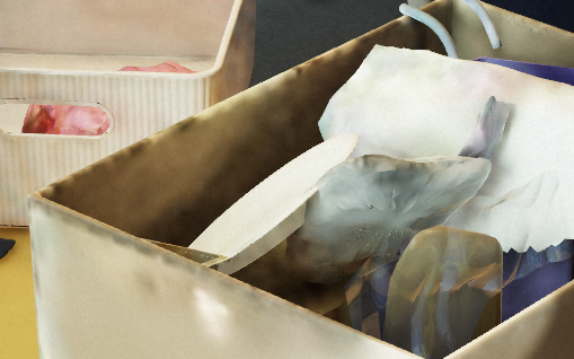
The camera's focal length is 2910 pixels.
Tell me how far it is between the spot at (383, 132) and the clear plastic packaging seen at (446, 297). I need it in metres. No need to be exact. 0.2
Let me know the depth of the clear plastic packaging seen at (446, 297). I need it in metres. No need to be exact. 1.9
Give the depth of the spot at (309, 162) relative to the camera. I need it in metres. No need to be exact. 2.1
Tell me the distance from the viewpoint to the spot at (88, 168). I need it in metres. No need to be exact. 2.1
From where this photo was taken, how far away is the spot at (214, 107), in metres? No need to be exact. 2.2
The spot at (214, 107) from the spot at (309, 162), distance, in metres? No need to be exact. 0.1
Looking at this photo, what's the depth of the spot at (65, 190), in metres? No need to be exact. 2.1
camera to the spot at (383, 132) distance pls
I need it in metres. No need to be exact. 2.1
